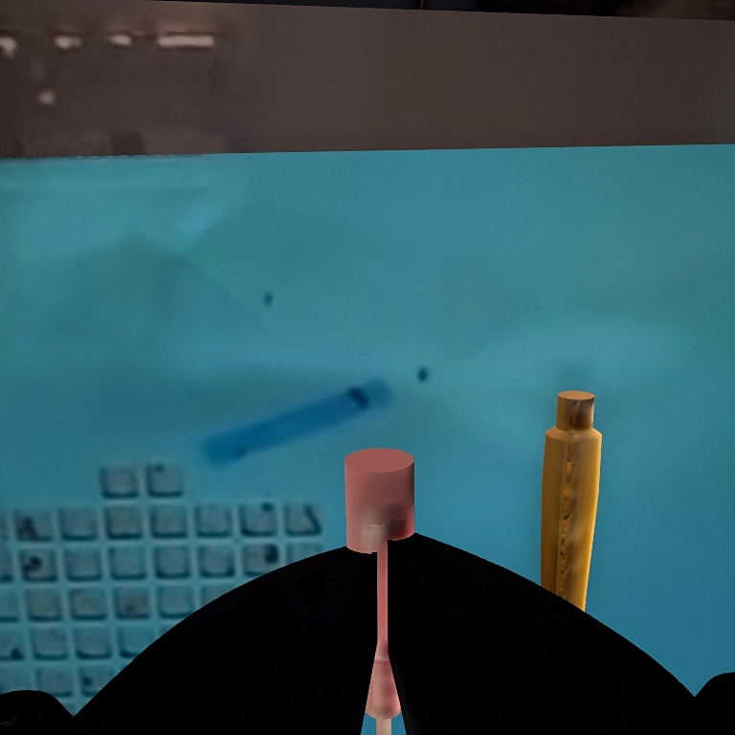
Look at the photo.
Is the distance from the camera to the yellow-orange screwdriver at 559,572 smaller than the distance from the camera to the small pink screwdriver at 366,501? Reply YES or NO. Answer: NO
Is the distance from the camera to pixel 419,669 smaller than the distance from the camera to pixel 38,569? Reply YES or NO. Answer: YES
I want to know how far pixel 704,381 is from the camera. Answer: approximately 5.3 inches
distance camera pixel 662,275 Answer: approximately 5.1 inches
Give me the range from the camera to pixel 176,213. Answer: approximately 5.0 inches
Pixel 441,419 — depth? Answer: approximately 5.3 inches
